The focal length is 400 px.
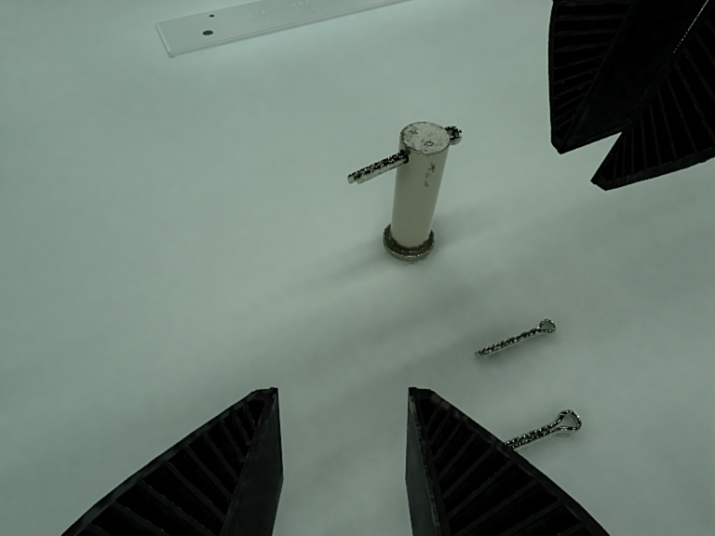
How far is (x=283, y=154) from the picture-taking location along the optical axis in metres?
0.245

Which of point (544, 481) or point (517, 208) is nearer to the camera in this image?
point (544, 481)

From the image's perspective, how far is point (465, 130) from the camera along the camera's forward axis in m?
0.258

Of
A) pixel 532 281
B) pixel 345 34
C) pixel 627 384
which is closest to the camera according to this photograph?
pixel 627 384

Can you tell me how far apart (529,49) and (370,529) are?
0.348 m

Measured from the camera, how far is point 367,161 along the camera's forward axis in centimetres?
24.1

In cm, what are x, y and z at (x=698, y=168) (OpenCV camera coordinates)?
(20.4, -5.9, 23.7)

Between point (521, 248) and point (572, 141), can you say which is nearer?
point (572, 141)

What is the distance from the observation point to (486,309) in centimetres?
18.3

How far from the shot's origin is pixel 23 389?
0.162 meters

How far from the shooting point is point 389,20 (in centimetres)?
34.6

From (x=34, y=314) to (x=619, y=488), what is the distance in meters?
0.252

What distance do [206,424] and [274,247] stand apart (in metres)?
0.136

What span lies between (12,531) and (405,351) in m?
0.152

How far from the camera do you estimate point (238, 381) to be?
0.164m

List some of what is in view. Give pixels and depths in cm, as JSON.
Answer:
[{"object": "short silver cotter pin", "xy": [503, 343], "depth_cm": 17.0}, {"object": "thick silver metal pin", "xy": [420, 146], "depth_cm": 14.8}, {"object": "long silver cotter pin", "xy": [386, 164], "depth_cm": 14.9}]

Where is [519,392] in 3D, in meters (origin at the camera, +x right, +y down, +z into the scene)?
(0.066, 0.051, 0.161)

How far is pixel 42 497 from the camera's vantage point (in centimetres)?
14.0
